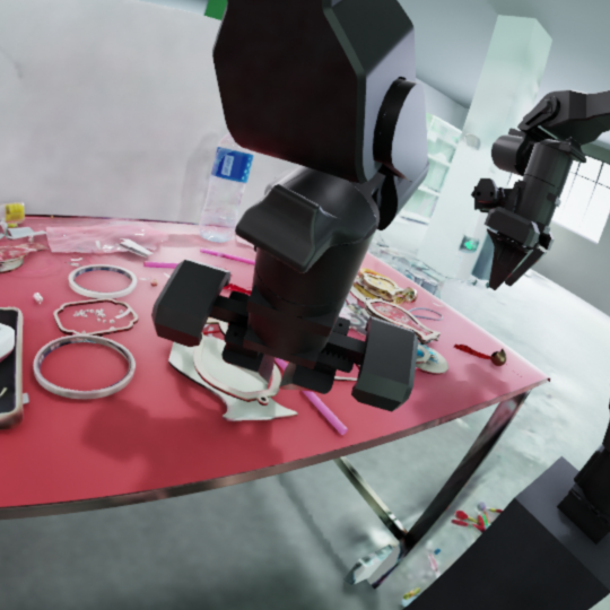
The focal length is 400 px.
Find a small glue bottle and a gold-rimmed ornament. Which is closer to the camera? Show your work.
Small glue bottle: at (5, 214), depth ≈ 51.0 cm
Gold-rimmed ornament: at (380, 281), depth ≈ 71.6 cm
Depths: 51.0 < 71.6
Closer: small glue bottle
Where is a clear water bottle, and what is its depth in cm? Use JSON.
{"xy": [220, 199], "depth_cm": 66.3}
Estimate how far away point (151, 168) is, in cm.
66.2
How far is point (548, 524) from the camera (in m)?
0.288
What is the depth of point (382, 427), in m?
0.363
